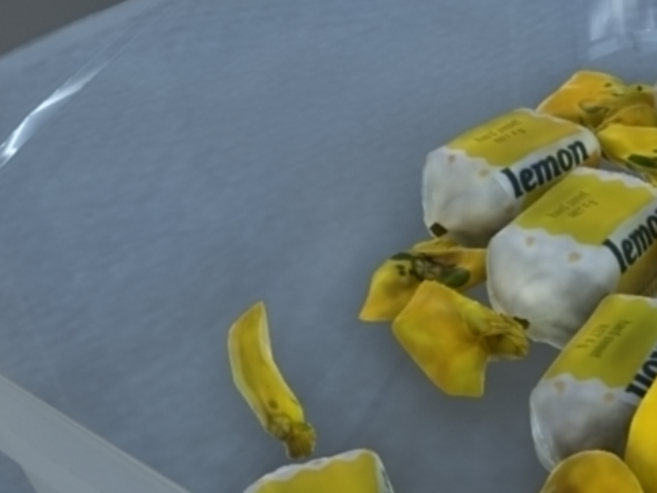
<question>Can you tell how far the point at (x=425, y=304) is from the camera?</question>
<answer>15.0 cm.</answer>
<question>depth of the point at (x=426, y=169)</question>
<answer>17.0 cm.</answer>
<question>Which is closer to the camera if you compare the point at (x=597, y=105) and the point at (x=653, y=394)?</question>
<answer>The point at (x=653, y=394).</answer>
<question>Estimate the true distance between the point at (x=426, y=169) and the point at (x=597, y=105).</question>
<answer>2.9 cm.</answer>
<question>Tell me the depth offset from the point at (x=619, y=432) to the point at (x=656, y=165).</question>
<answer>3.9 cm.</answer>
